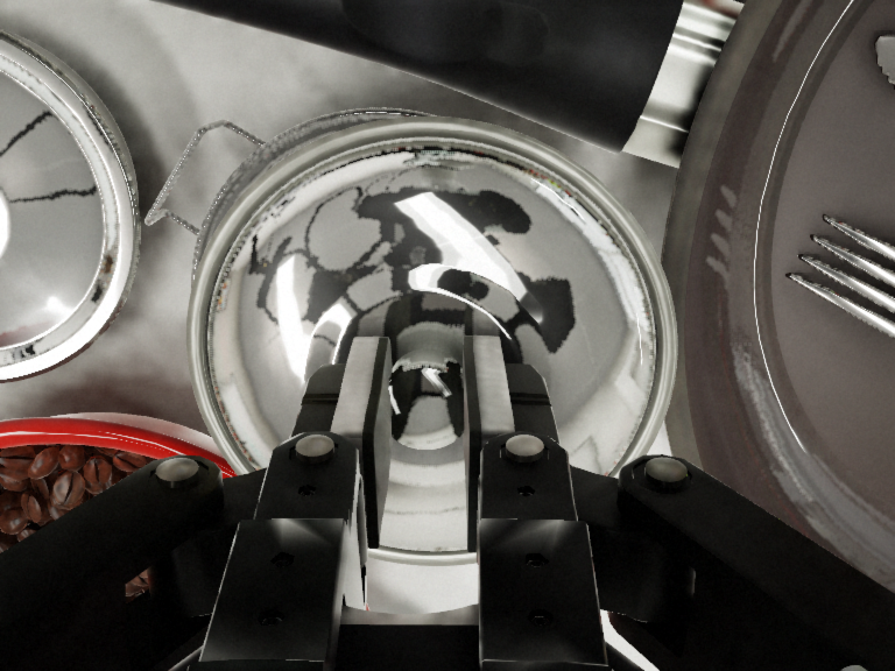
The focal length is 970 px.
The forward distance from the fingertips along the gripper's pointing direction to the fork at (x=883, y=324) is 0.09m.
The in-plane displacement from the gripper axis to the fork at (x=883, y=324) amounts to 0.13m right and 0.03m down.
